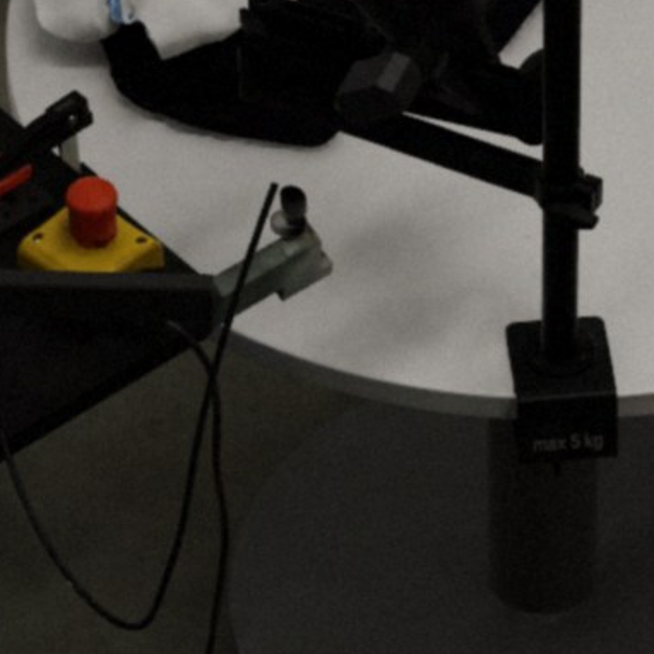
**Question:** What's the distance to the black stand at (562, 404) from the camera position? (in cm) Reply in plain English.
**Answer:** Its depth is about 330 cm.

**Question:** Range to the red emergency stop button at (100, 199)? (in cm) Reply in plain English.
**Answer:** Roughly 312 cm.

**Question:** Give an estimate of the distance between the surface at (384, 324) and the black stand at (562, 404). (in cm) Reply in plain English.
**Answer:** About 16 cm.

